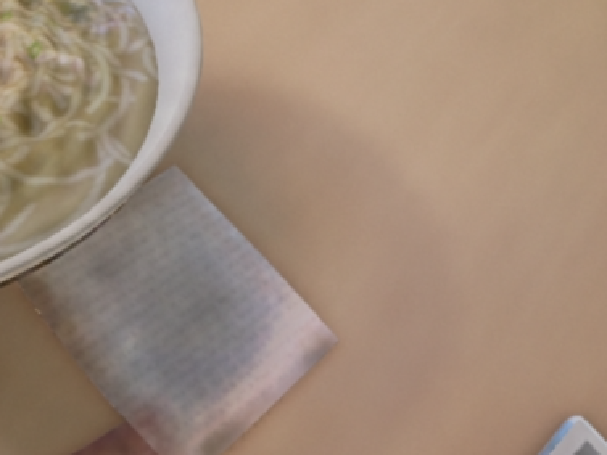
[request] What's the depth of pixel (87, 450) in this frame?
[reply] Roughly 10.9 inches.
[request] Quick one: pixel (89, 140) or pixel (216, 362), which is farther out from the camera?
[reply] Pixel (216, 362), by depth.
[request] How far does pixel (5, 73) lie from the point of view of this shot?
[reply] The depth is 10.2 inches.
